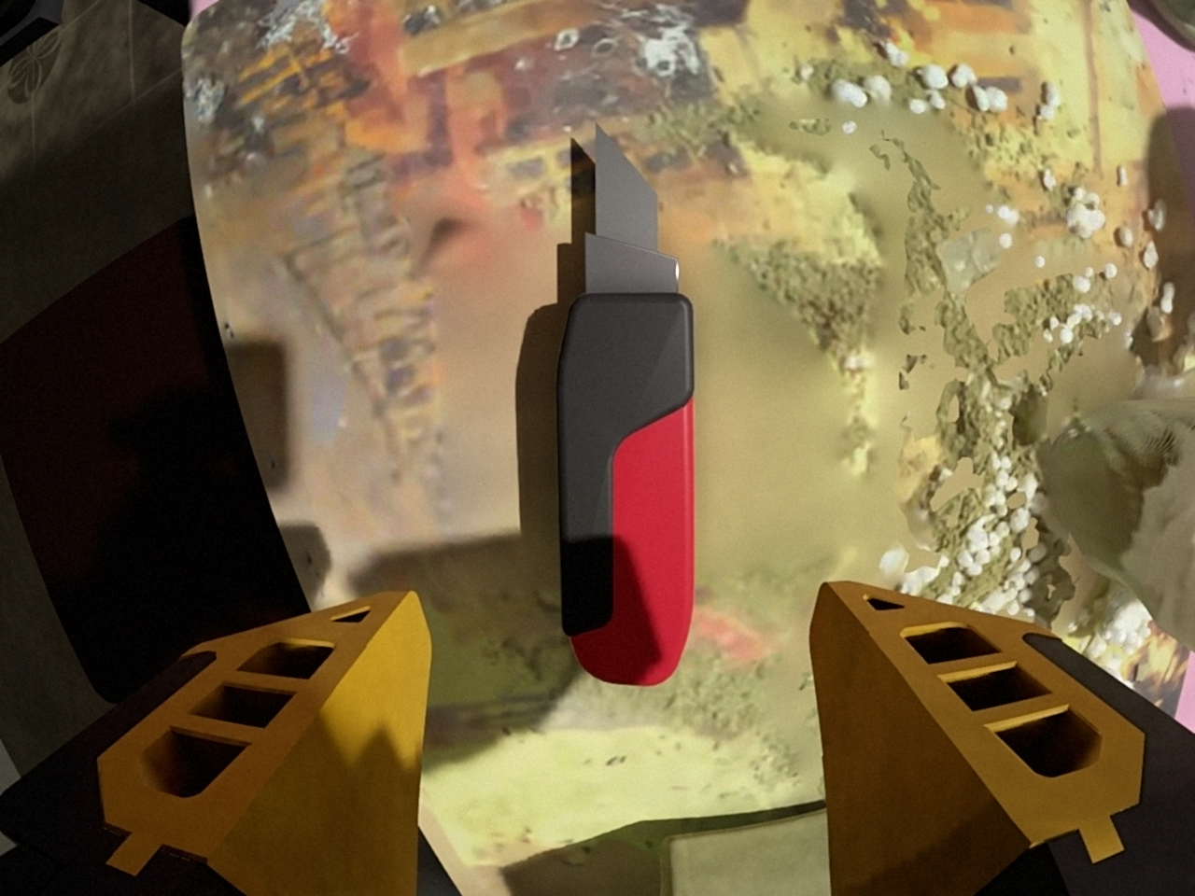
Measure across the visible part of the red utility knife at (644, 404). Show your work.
Actual span ≈ 3.0 cm
Opposite edges: (555, 404), (693, 404)
Span in pixels = 693 - 555 = 138 px
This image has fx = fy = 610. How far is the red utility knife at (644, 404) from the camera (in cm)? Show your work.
Distance from the camera = focal length × actual span / span in pixels = 610 × 3.0 / 138 = 13.3 cm
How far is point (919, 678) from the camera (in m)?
0.057
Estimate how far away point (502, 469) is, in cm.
15.5
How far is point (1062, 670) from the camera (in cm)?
5.2
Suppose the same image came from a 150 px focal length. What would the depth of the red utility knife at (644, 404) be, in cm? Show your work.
Distance from the camera = focal length × actual span / span in pixels = 150 × 3.0 / 138 = 3.3 cm
